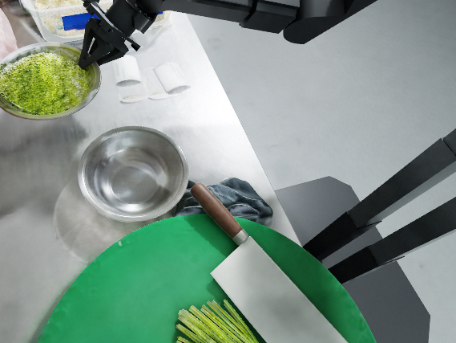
Determine the physical width of the empty steel bowl at (114,188).
Around 18.9 cm.
Which of the silver cleaver and the chopped greens at (48,94) is the camera farther from?
The chopped greens.
If I'm looking through this camera, how far away is the empty steel bowl at (114,188)?
Around 64.4 cm.
